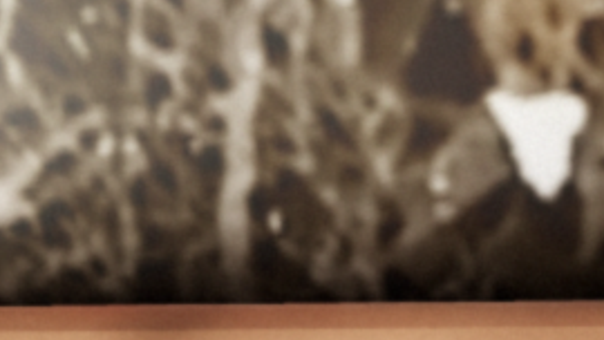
- Find the distance between the spot at (74, 88) and the camera. A rough figure will do.
- ~0.10m
- Need depth of the spot at (376, 218) from the camera. A rough figure will do.
- ~0.10m
- i need the depth for the spot at (437, 43)
A rough figure will do.
- ~0.09m
- What distance is the spot at (372, 166) from the camera at? A rough figure will do.
- ~0.10m
- what is distance between the spot at (466, 7) and the spot at (74, 88)
A rough figure will do.
- ~0.03m
- distance from the spot at (191, 81) to the spot at (376, 218)? A rough figure will do.
- ~0.02m
- Say the depth of the spot at (459, 307). A rough figure will do.
- ~0.09m
- i need the depth for the spot at (191, 81)
A rough figure will do.
- ~0.10m
